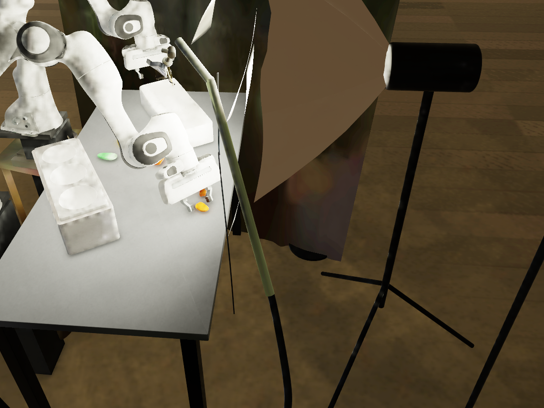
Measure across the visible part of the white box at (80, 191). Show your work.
Physical size ≈ 15.0 cm
Endpoints: (49, 203), (102, 184)
Apparent size = sqrt((102 - 49)^2 + (203 - 184)^2) = 56 px
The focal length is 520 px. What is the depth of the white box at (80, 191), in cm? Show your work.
Depth = focal length * physical size / apparent size = 520 * 15.0 / 56 = 139.3 cm
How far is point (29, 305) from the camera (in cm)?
128.0
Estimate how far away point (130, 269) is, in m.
1.37
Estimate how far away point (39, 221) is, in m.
1.53
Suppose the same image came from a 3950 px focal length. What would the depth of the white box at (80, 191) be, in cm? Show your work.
Depth = focal length * physical size / apparent size = 3950 * 15.0 / 56 = 1058.0 cm
